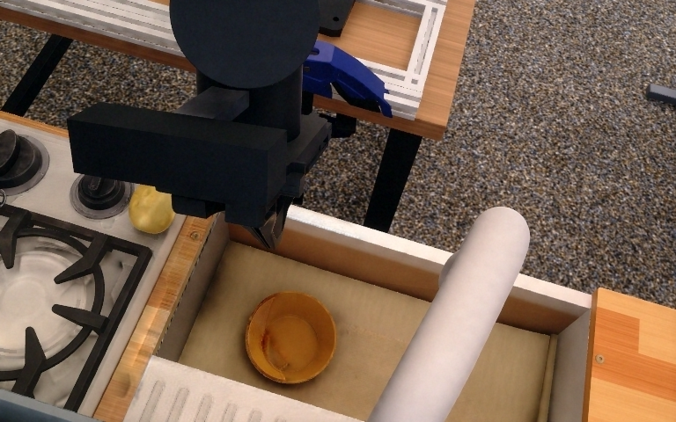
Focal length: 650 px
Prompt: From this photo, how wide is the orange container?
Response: Roughly 7.9 centimeters

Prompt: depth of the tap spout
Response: Roughly 23.7 centimeters

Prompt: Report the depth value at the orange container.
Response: Roughly 57.9 centimeters

